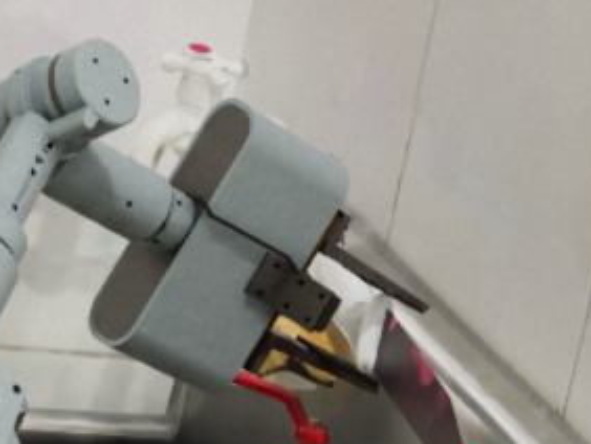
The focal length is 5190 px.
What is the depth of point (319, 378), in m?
3.327
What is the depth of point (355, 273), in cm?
304.8
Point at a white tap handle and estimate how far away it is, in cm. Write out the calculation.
Pixel: (198, 57)
Endpoints: (167, 52), (247, 78)
Span in pixels = sqrt((247 - 167)**2 + (78 - 52)**2) = 84 px
Actual span ~ 5.5 cm
Distance from the camera = focal length * actual span / span in pixels = 5190 * 5.5 / 84 = 339.8 cm
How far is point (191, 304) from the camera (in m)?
2.966
